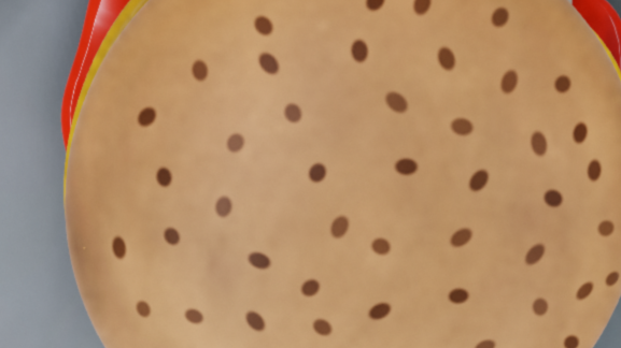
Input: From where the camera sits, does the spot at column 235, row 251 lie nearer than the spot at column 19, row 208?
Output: Yes
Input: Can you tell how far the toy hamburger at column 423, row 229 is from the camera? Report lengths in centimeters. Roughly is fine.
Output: 11 centimetres
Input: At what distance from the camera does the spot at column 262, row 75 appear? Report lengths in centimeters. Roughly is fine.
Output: 11 centimetres
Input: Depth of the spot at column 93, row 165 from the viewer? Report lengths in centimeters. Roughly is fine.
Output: 12 centimetres
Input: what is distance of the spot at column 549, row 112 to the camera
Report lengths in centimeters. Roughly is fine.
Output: 11 centimetres
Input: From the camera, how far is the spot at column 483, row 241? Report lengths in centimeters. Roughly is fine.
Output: 11 centimetres
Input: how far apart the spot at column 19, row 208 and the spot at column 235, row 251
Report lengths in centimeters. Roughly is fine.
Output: 8 centimetres
